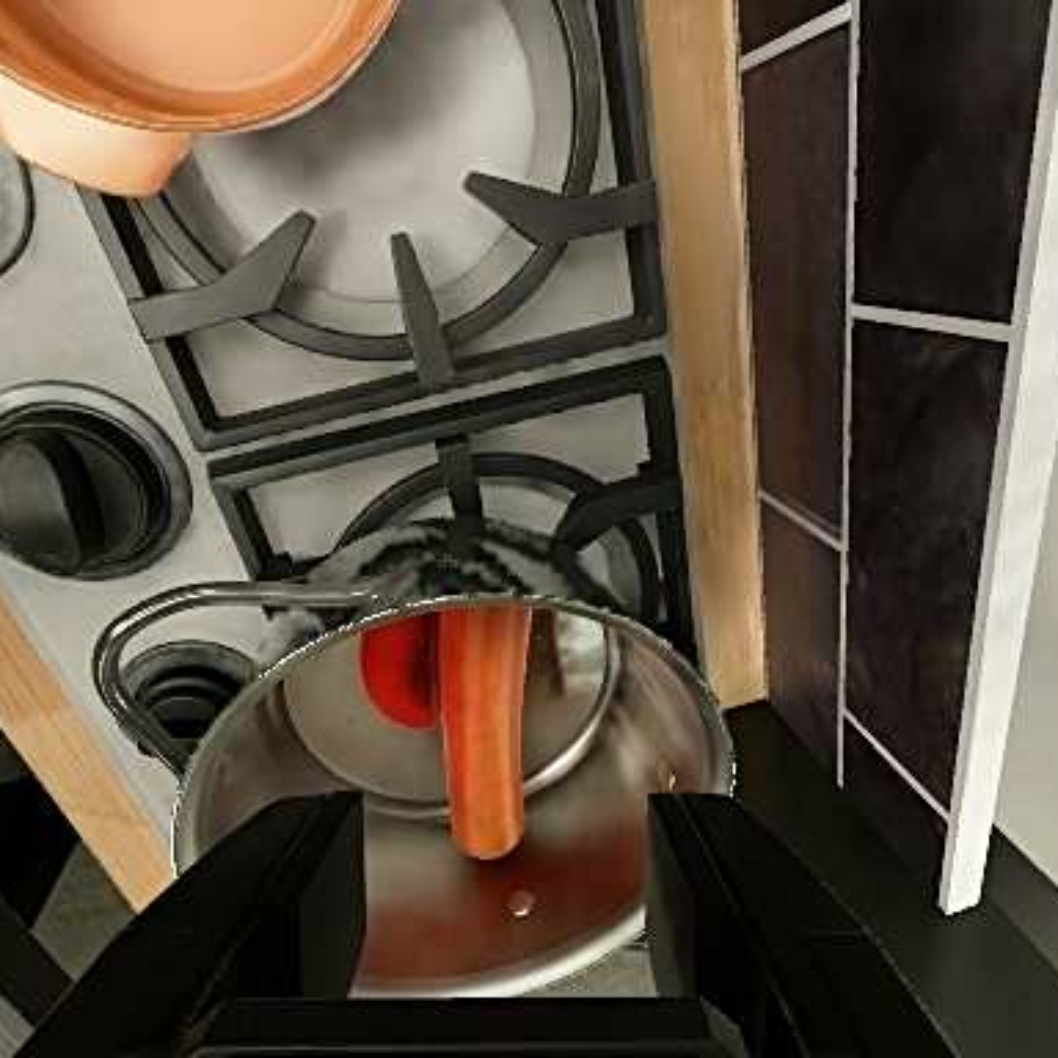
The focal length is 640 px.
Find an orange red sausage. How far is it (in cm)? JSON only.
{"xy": [497, 640], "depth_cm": 16.8}
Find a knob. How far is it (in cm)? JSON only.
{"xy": [42, 464], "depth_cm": 15.6}
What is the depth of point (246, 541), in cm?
18.5
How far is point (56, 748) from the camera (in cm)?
22.7
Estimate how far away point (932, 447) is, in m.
0.146
